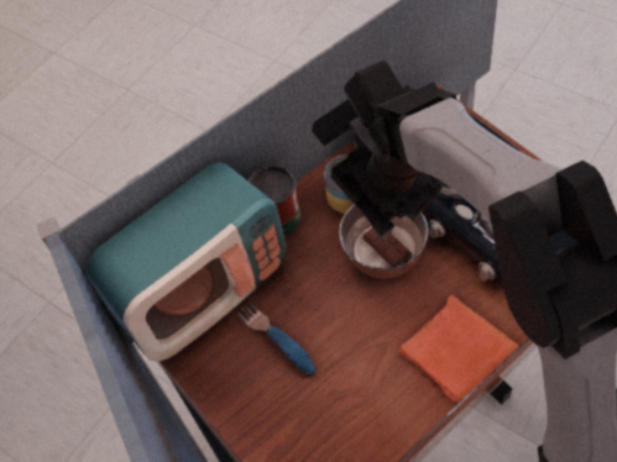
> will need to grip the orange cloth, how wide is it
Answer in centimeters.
About 9.8 cm
